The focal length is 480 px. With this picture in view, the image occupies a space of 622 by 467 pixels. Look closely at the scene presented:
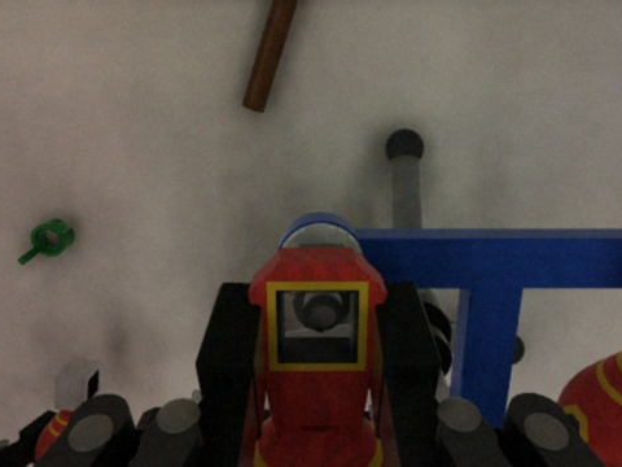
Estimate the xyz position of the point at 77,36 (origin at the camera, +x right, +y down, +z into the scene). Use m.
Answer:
(-0.111, -0.094, 0.232)

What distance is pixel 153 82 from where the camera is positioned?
23.8 cm

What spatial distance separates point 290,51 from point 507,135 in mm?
115

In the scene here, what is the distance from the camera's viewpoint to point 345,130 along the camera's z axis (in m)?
0.243

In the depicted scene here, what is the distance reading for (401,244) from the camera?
0.106 metres

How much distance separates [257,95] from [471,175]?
115 mm

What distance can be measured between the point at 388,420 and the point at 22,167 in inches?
10.02

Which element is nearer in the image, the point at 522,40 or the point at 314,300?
the point at 314,300

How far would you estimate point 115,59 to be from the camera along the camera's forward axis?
0.235m

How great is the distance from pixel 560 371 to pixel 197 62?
10.48 inches

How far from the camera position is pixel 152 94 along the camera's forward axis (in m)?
0.240

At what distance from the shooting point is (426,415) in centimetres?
6.2

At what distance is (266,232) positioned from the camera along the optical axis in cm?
26.2

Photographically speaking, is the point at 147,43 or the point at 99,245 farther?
the point at 99,245

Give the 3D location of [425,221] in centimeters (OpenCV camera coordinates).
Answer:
(6.1, -0.7, 25.8)

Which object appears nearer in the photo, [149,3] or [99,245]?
[149,3]

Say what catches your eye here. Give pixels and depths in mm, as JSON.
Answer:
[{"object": "wing nut", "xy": [44, 244], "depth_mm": 259}, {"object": "tripod", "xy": [404, 170], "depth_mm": 225}, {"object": "mallet", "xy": [275, 44], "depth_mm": 219}]

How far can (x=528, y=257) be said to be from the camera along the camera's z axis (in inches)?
4.21
